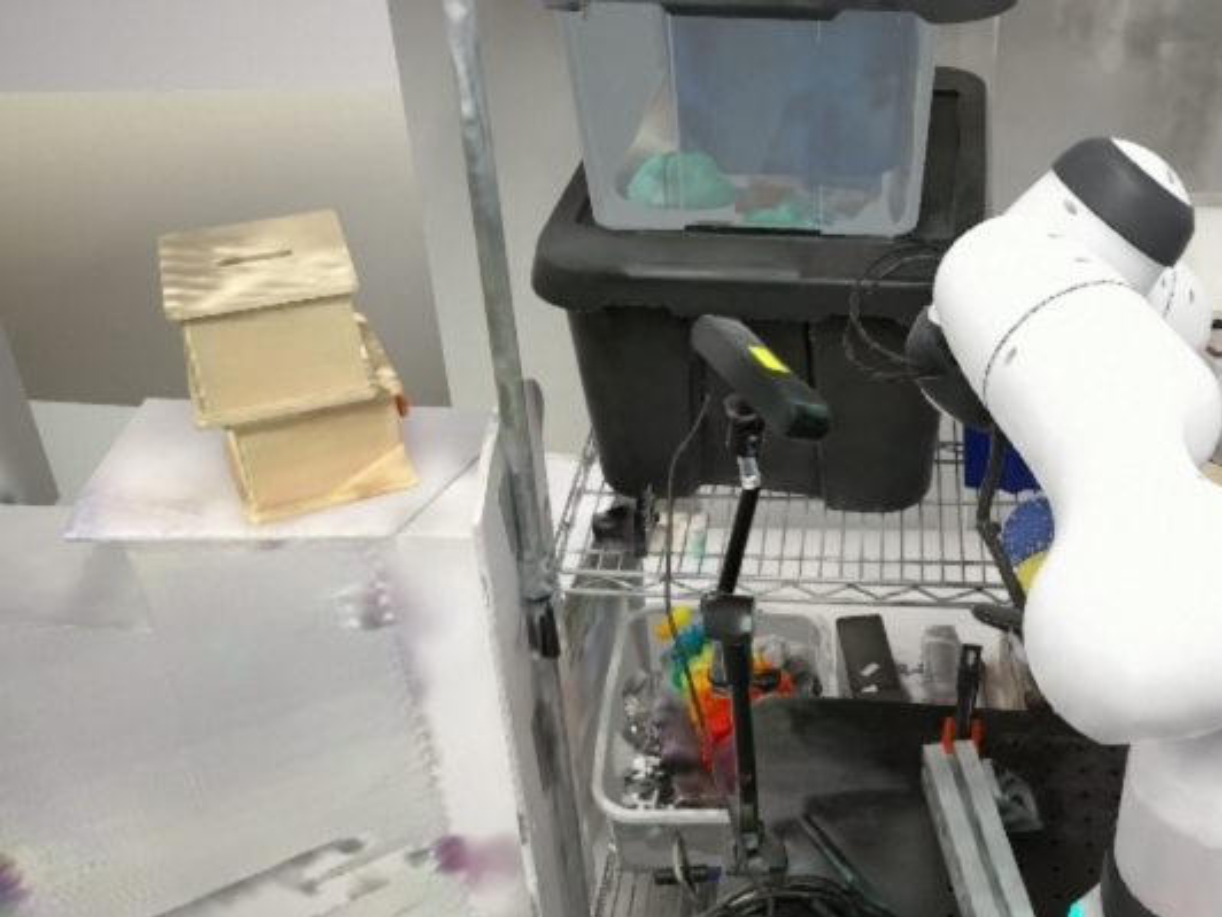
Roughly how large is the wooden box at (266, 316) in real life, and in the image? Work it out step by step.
Actual span ≈ 14.7 cm
Endpoints: (181, 333), (350, 301)
Apparent span = √((350 − 181)² + (333 − 301)²) = 172 px
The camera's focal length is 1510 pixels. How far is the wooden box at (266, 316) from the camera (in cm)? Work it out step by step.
Distance = focal length × actual span ÷ apparent span = 1510 × 14.7 ÷ 172 = 129.1 cm
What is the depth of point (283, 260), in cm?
137.1
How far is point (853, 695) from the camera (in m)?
2.029
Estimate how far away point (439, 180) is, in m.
2.455
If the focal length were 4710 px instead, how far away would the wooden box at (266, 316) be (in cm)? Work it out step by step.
Distance = focal length × actual span ÷ apparent span = 4710 × 14.7 ÷ 172 = 402.5 cm
